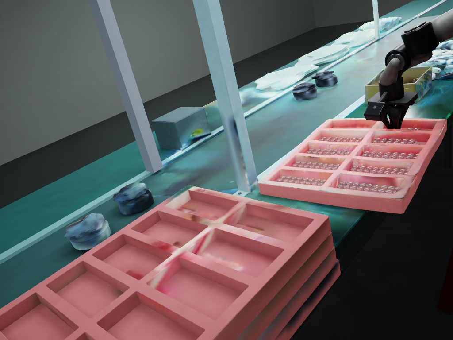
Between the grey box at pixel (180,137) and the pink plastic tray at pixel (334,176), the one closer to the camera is the pink plastic tray.
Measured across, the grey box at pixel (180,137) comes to 7.3 in.
